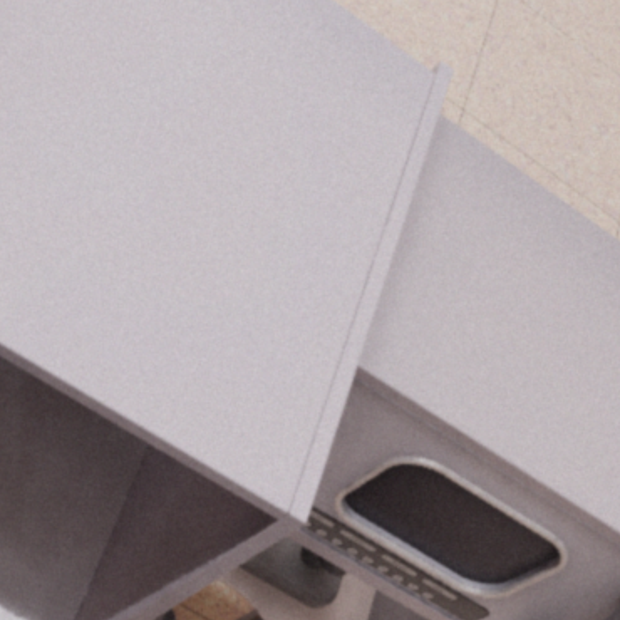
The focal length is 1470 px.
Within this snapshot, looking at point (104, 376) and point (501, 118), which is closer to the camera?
point (104, 376)

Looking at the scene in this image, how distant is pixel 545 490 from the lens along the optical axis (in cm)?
72.7

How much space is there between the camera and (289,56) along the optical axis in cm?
71.6

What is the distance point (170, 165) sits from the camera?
2.115 feet

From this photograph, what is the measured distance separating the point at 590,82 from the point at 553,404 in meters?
1.676

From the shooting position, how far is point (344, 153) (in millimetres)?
707

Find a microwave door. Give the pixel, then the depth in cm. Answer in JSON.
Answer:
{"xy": [567, 572], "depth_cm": 78.0}

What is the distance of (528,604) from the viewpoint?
81.5 centimetres

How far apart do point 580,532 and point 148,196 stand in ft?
0.947

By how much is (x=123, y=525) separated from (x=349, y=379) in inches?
8.79

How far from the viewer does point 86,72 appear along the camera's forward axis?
2.108 ft

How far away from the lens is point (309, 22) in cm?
73.5

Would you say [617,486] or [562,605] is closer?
[617,486]

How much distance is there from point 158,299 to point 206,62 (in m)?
0.135

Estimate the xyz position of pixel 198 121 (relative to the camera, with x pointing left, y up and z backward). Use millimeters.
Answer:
(50, 85, -665)

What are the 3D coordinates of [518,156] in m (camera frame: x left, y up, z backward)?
(-0.308, 0.227, -2.161)

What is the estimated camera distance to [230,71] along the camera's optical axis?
0.690 metres

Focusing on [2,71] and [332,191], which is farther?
[332,191]
